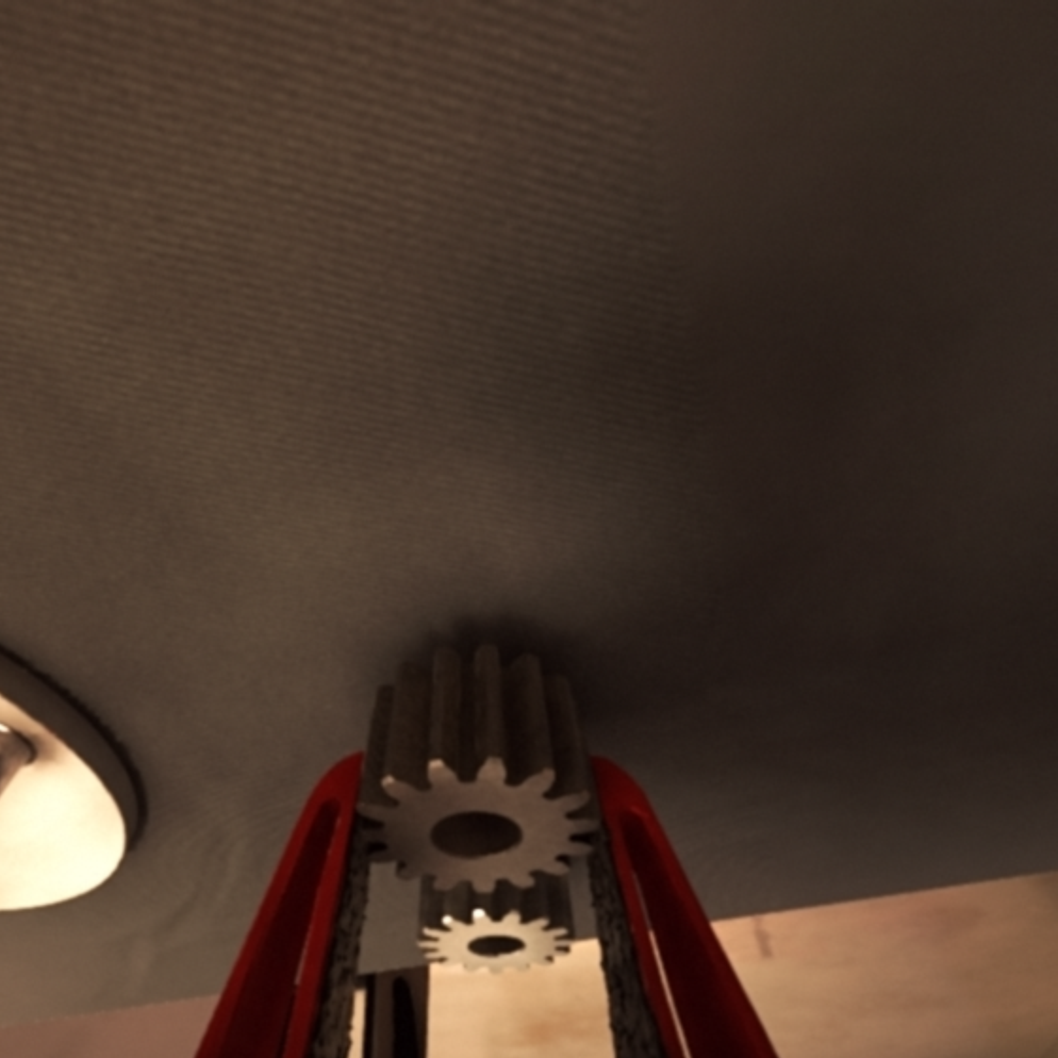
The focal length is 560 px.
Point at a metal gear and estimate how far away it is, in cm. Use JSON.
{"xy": [493, 772], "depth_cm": 8.3}
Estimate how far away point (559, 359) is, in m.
0.079
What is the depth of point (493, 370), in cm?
8.0
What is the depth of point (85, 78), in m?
0.061
